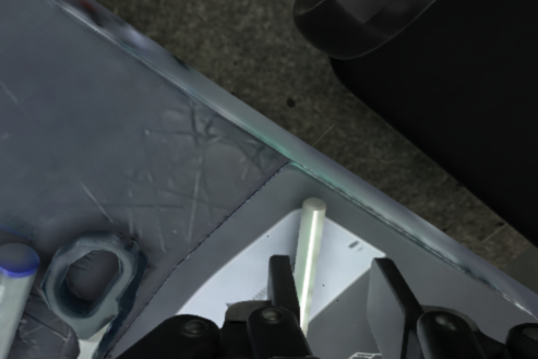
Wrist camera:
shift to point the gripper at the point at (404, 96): Right: 11 centimetres, up: 3 centimetres.
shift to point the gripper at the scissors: Left: 8 centimetres, down: 3 centimetres.
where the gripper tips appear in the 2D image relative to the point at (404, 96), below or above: Below.
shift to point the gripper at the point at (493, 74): Right: 19 centimetres, up: 5 centimetres.
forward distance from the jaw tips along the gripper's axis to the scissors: 3 centimetres.
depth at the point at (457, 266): 20 centimetres.
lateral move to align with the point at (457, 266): Right: 5 centimetres.
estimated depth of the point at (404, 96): 48 centimetres.
